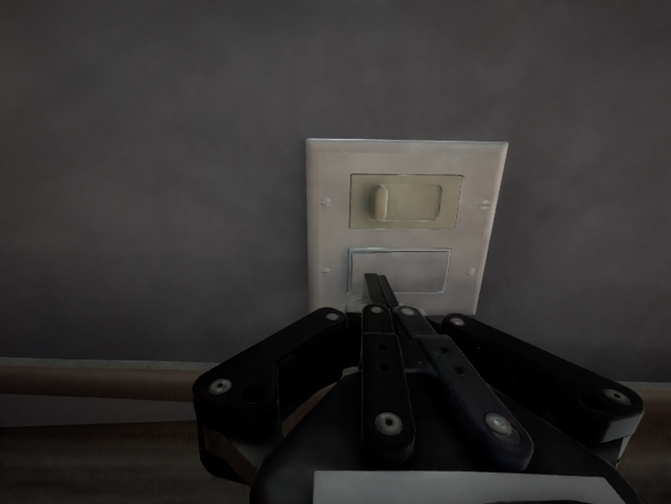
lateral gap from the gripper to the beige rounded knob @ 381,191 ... right 0.7 cm
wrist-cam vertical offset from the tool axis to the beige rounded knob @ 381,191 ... up 5.1 cm
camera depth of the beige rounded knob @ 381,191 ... 17.9 cm
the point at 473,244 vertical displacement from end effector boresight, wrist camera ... up 1.5 cm
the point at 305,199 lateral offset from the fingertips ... left 3.8 cm
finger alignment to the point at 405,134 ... right 2.2 cm, then up 8.2 cm
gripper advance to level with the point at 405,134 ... 3.9 cm
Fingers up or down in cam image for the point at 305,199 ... up
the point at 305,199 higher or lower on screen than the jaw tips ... higher
